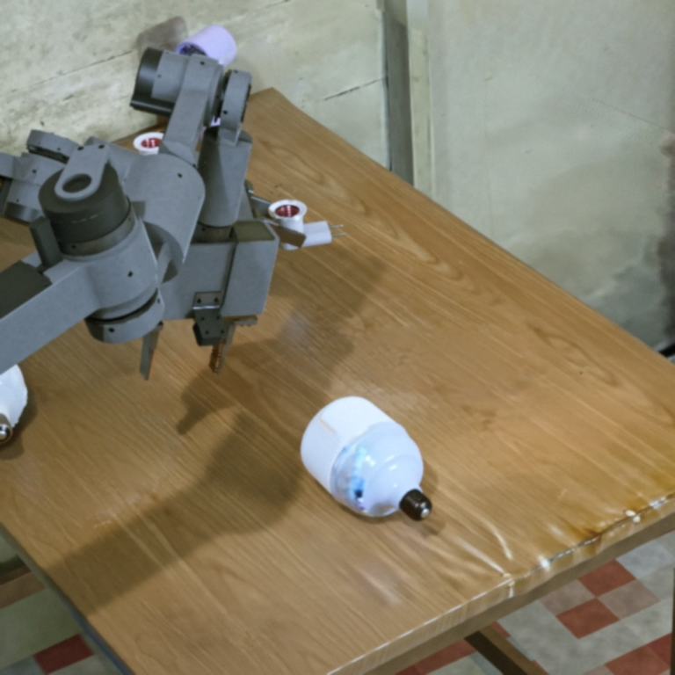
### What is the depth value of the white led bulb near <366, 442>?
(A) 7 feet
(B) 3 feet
A

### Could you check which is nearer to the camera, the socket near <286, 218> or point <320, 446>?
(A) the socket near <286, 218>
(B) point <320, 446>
B

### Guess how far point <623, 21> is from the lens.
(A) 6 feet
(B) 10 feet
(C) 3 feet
B

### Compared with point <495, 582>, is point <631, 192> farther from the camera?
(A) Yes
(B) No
A

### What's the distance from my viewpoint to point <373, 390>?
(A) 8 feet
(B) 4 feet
A

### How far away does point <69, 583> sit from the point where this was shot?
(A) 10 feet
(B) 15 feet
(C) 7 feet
C

